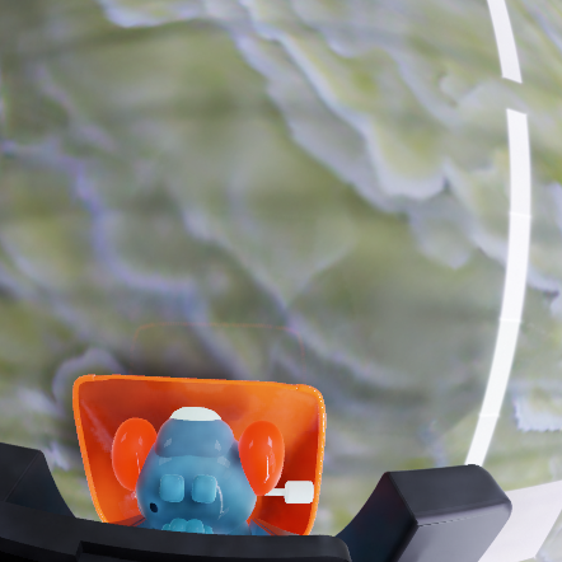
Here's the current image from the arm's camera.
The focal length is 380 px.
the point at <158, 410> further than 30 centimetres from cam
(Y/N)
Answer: N
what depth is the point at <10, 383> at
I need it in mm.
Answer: It's about 152 millimetres away.
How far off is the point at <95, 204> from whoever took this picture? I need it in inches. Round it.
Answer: About 6 inches from the camera.
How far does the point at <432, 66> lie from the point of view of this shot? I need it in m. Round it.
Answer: Depth: 0.14 metres.
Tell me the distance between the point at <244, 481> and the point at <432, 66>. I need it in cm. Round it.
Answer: That's roughly 18 centimetres.
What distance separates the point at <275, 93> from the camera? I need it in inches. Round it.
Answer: Its depth is about 6 inches.
